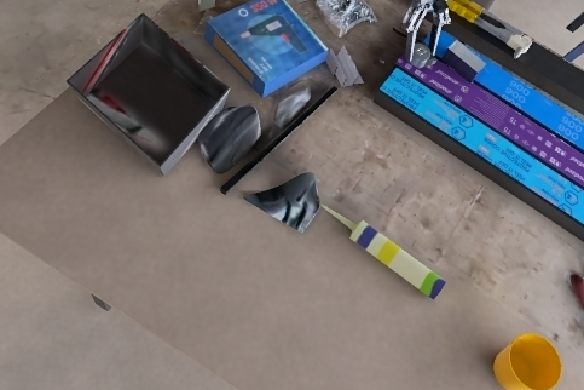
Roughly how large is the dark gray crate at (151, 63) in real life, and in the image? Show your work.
Real size ≈ 25.9 cm
Opposite edges: (104, 47), (199, 134)
Apparent size = √((199 - 104)² + (134 - 47)²) = 129 px
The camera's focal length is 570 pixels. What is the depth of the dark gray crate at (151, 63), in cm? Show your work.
Distance = focal length · real size / apparent size = 570 · 25.9 / 129 = 114.4 cm
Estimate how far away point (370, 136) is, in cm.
132.1
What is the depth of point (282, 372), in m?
1.041
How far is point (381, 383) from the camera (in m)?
1.073
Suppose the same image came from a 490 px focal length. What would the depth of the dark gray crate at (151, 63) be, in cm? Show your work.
Distance = focal length · real size / apparent size = 490 · 25.9 / 129 = 98.4 cm
